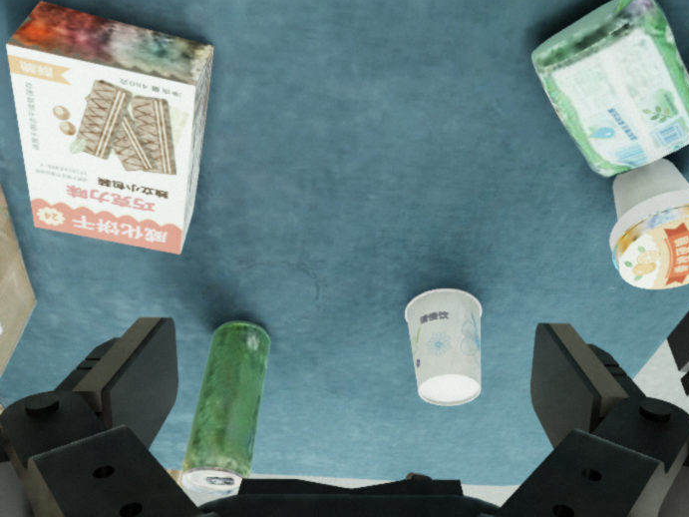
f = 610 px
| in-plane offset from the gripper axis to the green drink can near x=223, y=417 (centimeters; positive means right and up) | -11.9, -21.7 |
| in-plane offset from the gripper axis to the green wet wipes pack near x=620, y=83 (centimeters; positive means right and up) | 15.1, 6.0 |
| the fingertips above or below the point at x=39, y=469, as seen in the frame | above |
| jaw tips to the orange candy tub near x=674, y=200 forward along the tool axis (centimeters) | 24.0 |
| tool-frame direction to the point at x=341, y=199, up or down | down |
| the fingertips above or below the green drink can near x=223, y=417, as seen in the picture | above |
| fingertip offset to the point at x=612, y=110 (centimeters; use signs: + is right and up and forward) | 15.3, 4.3, 23.5 |
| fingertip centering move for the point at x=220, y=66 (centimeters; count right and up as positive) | -8.9, 6.9 |
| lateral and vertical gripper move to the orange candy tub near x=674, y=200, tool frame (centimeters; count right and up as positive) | 20.0, -1.3 |
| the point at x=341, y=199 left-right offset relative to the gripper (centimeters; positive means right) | -1.7 |
